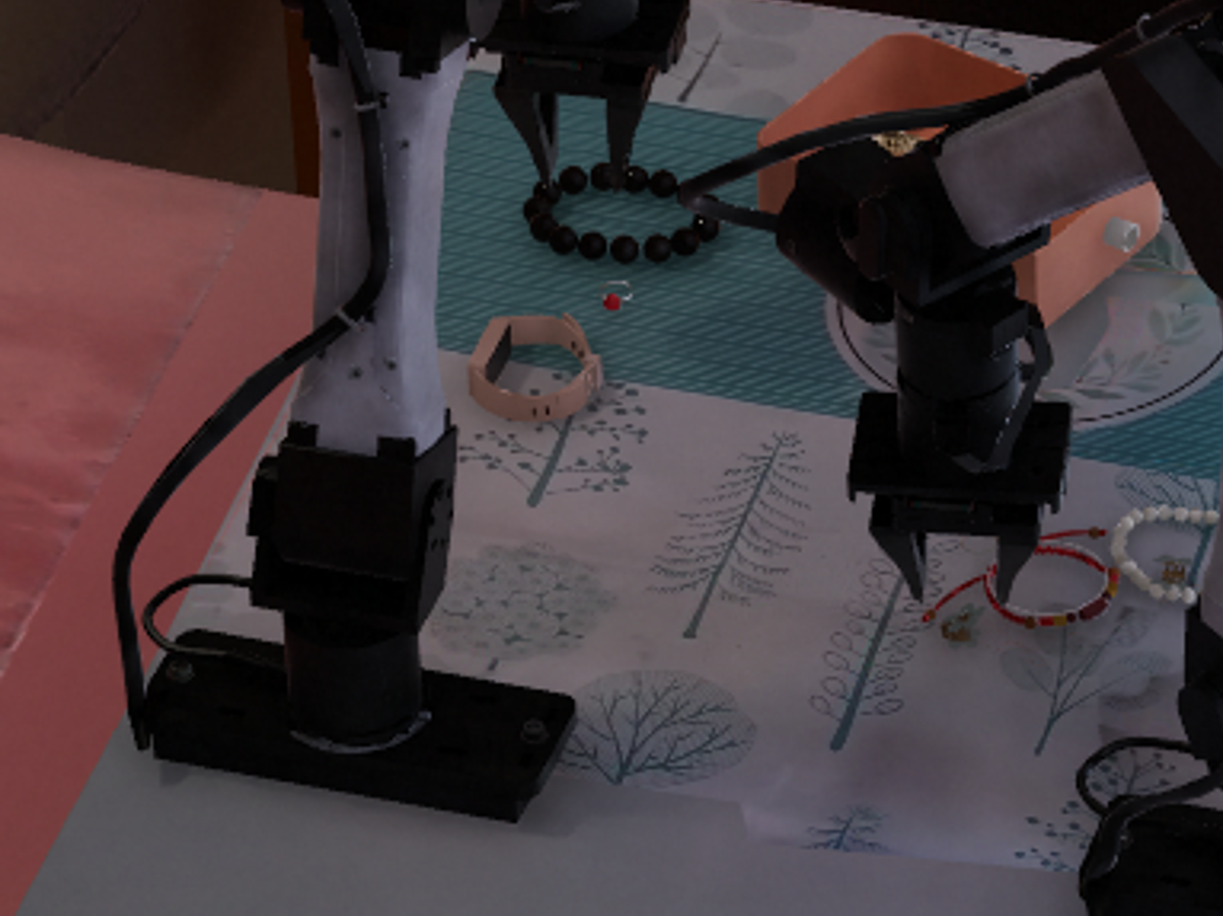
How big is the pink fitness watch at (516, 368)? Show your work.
Physical size ≈ 6.7 cm
Opposite edges: (466, 371), (599, 364)
Apparent size = sqrt((599 - 466)^2 + (371 - 364)^2) = 133 px
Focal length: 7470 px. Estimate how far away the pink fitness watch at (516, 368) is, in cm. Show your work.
Distance from the camera = focal length * physical size / apparent size = 7470 * 6.7 / 133 = 376.3 cm
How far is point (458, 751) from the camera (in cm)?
348.4
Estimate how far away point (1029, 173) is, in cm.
332.6
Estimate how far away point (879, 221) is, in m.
3.384
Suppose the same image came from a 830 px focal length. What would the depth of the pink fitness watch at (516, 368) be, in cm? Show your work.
Distance from the camera = focal length * physical size / apparent size = 830 * 6.7 / 133 = 41.8 cm
